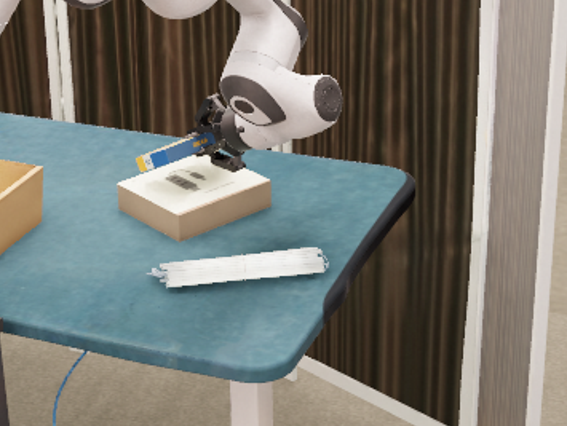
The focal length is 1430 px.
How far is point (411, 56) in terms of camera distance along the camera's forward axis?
2.723 metres

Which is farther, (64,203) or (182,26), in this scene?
(182,26)

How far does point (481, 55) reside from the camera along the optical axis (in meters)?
2.595

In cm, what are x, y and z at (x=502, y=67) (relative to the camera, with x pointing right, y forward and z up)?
(37.9, 249.5, 25.2)

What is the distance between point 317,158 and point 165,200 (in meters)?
0.375

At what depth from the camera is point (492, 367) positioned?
2.682 metres

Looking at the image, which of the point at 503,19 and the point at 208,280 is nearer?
the point at 208,280

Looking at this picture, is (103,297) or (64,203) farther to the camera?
(64,203)

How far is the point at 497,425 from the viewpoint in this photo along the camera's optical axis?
2.646 meters

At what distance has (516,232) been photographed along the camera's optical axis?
2394 millimetres

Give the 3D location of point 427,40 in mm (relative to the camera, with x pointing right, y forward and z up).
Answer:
(269, 2682, 323)

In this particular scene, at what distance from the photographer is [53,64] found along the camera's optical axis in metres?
3.104

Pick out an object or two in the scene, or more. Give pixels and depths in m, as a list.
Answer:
- white product box (205,190): 2.383 m

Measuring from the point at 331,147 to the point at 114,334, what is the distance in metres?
1.008

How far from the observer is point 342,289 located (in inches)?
85.95

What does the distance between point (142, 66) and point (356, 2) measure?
536mm

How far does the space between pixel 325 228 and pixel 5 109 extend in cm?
113.8

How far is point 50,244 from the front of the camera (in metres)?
2.320
